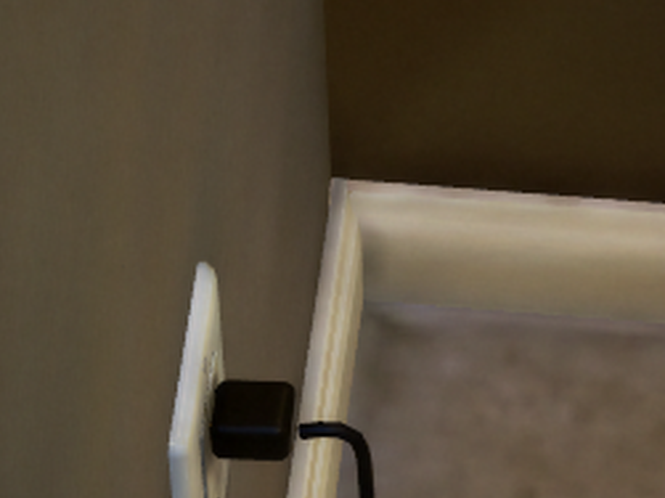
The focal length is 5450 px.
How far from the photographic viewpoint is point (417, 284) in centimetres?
209.5

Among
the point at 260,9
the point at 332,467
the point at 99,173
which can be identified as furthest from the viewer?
the point at 332,467

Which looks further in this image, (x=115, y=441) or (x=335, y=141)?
(x=335, y=141)

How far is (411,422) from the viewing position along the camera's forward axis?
2.074 m

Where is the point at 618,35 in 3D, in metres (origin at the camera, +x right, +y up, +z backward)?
(0.104, 0.077, -1.972)

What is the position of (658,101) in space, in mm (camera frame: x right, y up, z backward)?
(120, 54, -2002)

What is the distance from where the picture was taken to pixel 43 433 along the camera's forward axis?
1332 mm

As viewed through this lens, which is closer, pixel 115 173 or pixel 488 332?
pixel 115 173

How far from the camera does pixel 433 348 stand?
2.094 m

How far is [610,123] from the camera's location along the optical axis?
201.5 centimetres

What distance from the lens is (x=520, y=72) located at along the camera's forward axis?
1.997 metres

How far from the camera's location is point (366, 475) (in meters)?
1.650

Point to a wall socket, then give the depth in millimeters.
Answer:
(194,401), 1612 millimeters

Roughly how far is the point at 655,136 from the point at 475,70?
7.4 cm

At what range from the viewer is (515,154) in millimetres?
2038

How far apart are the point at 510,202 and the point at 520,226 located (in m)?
0.012

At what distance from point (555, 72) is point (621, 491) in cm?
16.9

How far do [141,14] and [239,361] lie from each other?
343mm
